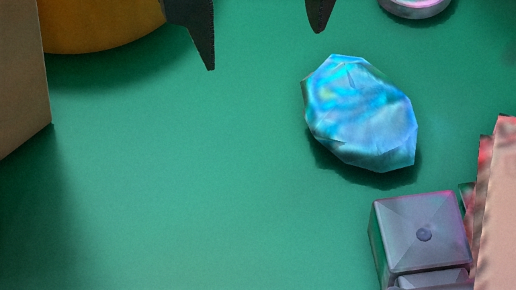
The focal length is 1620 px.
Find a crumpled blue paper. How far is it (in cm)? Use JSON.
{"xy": [341, 87], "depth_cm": 62.3}
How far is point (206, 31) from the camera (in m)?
0.444
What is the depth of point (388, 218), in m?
0.587
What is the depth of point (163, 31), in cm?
66.2
